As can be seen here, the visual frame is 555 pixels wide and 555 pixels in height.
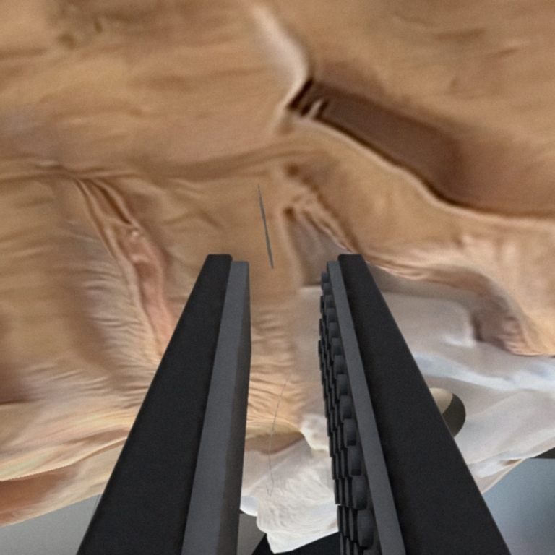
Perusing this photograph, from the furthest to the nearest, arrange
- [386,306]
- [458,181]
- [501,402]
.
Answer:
[501,402] > [458,181] > [386,306]

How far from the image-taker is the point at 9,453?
0.12 metres

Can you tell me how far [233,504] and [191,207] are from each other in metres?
0.06

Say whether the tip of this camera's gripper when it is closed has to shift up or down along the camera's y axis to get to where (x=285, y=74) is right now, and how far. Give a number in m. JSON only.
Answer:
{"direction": "up", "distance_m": 0.045}

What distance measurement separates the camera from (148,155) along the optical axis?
92 millimetres

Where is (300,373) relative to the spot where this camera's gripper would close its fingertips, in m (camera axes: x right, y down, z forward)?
(0.004, 0.015, 0.026)

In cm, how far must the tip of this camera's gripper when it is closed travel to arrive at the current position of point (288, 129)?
3.5

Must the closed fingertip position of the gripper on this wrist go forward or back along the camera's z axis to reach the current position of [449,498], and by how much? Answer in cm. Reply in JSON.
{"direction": "back", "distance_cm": 4.9}

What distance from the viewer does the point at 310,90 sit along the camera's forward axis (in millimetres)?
101

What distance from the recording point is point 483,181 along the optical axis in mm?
102

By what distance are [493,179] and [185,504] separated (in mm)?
84

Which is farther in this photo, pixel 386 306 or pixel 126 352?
pixel 126 352

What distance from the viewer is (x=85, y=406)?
132mm

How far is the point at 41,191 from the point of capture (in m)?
0.10

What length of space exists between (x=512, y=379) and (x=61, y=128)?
125mm

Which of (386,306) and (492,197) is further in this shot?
(492,197)

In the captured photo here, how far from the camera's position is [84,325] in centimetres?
12.1

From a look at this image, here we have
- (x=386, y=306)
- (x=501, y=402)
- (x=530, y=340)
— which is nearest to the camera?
(x=386, y=306)

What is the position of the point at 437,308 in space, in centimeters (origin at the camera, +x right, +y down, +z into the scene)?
(3.7, 0.7, 12.3)

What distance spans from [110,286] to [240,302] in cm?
4.6

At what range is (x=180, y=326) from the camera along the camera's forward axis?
0.241 feet

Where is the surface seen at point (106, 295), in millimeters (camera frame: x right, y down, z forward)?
(-38, 4, 117)

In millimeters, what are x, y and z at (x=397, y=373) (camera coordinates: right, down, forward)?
(14, 12, 64)

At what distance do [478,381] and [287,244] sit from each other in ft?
0.23

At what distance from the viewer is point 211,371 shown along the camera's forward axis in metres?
0.07

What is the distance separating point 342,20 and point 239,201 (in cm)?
3.9

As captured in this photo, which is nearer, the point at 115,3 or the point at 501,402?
the point at 115,3
